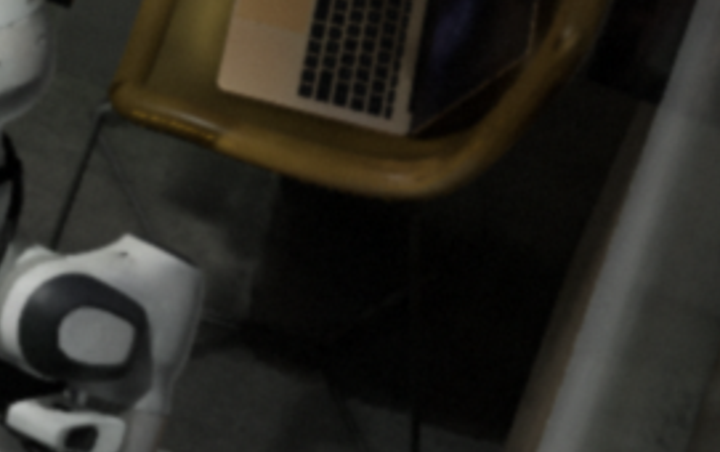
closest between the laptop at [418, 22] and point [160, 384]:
point [160, 384]
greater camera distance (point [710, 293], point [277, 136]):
point [277, 136]
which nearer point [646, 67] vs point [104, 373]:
point [104, 373]
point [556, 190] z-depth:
3.68 m
